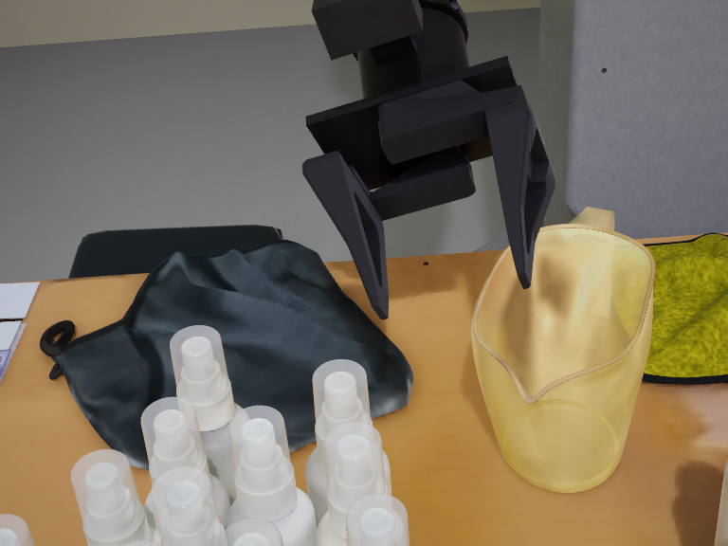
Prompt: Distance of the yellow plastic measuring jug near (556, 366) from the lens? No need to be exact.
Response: approx. 64 centimetres

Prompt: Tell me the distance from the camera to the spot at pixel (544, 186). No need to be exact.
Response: approx. 53 centimetres

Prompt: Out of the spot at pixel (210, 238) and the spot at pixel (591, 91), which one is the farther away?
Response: the spot at pixel (210, 238)

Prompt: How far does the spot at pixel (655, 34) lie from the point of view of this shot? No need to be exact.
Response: approx. 82 centimetres

